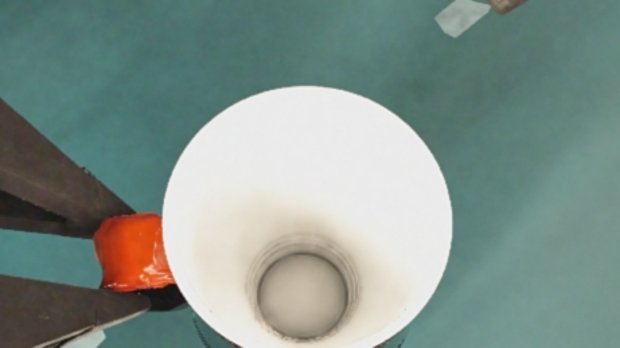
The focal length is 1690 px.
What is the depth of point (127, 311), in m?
0.49
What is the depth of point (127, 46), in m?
0.65
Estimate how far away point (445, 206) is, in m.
0.47
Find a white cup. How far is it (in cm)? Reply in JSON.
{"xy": [314, 266], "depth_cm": 54.6}
